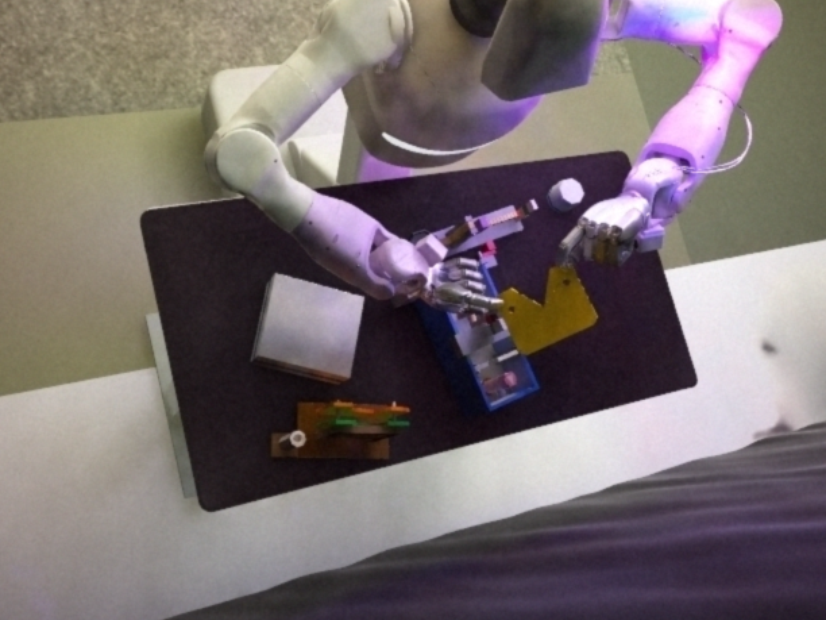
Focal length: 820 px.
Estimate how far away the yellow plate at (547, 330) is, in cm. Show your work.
Actual size ≈ 15.0 cm
Edge pixels: (507, 327), (585, 290)
Size in the image = √((585 - 507)² + (327 - 290)²) = 86 px
Distance from the camera = focal length × actual size / size in the image = 820 × 15.0 / 86 = 143.0 cm
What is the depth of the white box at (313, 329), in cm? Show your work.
Actual size ≈ 19.4 cm
Edge pixels: (259, 317), (356, 340)
Size in the image = √((356 - 259)² + (340 - 317)²) = 100 px
Distance from the camera = focal length × actual size / size in the image = 820 × 19.4 / 100 = 159.1 cm
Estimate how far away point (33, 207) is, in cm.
226.4
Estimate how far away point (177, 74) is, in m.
2.48
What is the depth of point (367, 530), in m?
2.39
